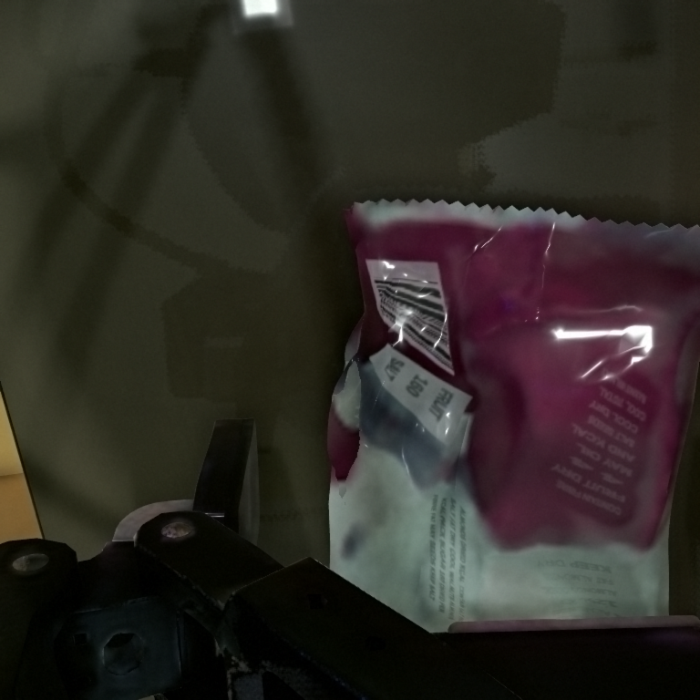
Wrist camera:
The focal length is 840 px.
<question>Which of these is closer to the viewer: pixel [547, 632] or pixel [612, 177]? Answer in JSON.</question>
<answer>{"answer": "pixel [547, 632]"}</answer>
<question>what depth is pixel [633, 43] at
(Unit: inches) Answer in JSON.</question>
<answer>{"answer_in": 5.9}</answer>
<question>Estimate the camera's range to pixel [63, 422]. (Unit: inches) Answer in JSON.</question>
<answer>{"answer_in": 6.7}</answer>
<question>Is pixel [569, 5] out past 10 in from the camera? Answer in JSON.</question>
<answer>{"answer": false}</answer>
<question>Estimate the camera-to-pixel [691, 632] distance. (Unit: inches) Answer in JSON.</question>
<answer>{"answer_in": 3.7}</answer>
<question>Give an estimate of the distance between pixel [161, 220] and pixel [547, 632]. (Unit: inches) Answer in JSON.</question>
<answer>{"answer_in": 4.0}</answer>
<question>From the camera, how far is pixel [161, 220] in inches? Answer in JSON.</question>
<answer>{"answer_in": 6.2}</answer>
